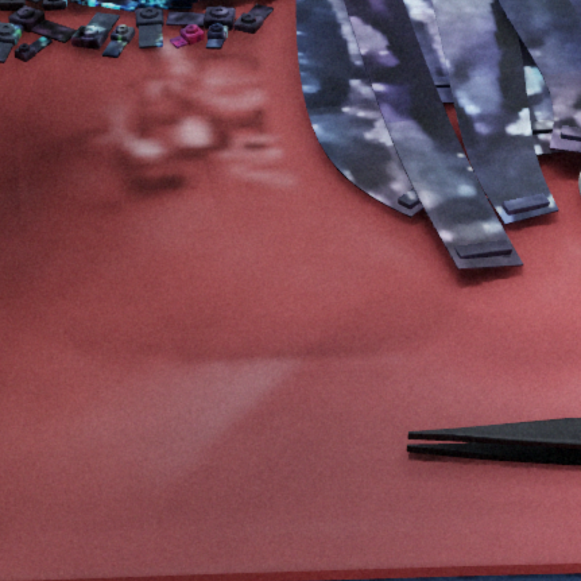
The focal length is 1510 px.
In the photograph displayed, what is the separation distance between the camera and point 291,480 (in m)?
0.292

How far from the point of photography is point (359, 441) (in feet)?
0.984

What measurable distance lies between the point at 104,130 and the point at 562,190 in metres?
0.115

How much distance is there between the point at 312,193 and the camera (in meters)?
0.362

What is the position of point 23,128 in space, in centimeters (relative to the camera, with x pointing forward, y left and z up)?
(38.3, 6.8, 4.1)

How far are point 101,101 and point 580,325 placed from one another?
140mm

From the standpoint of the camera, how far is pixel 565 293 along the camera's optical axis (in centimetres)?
33.5

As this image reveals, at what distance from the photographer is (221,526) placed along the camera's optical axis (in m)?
0.284

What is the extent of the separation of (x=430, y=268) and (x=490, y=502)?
2.73 inches

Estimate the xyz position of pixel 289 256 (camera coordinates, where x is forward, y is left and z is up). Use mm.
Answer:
(344, 0, 8)

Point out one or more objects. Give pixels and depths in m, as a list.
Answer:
- dark strip (402, 115): 0.376 m

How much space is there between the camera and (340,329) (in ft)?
1.071

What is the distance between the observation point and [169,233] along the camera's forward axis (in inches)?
13.81

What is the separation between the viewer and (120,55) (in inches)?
16.06
